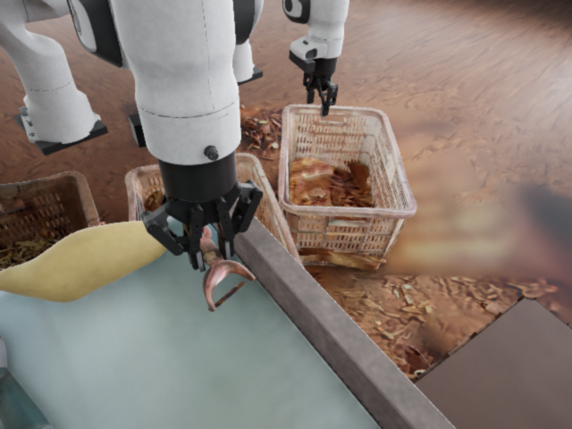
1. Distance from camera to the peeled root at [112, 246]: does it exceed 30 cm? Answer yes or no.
Yes.
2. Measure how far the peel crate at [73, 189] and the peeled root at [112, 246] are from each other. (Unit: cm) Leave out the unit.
68.9
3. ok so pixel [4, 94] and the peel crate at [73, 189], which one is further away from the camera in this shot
pixel [4, 94]
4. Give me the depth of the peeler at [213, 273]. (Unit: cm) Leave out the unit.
46.2
